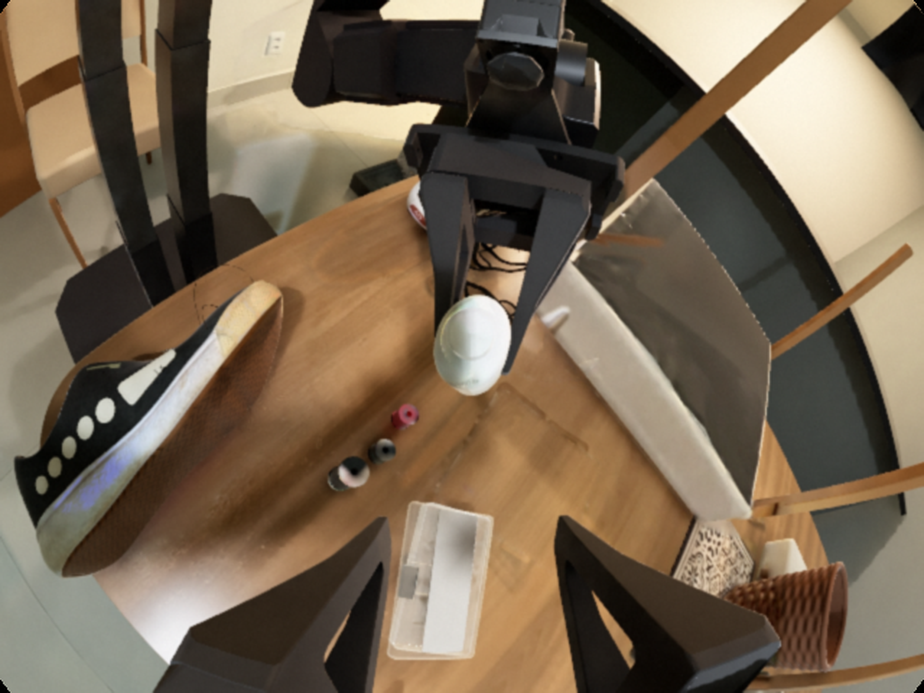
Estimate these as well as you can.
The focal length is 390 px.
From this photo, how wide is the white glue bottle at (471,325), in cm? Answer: 2.6 cm
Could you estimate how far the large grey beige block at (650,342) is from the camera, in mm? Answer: 398 mm
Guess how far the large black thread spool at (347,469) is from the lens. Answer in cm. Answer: 24.2 cm
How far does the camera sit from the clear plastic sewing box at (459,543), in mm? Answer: 291 mm
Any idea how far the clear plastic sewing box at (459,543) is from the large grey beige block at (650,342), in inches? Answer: 11.3 in
